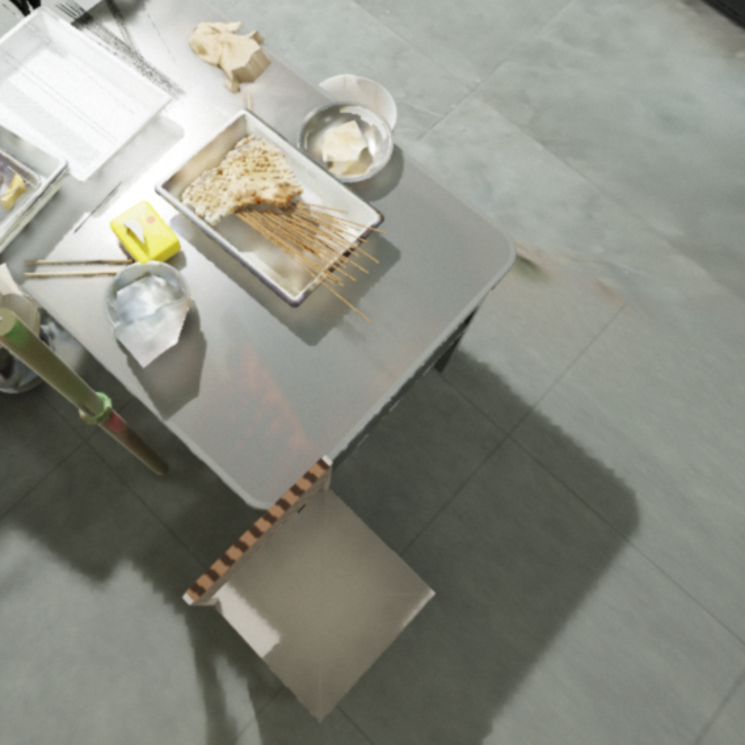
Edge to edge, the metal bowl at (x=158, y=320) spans 0.17 meters.
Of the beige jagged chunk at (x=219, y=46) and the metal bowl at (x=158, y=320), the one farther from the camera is the beige jagged chunk.
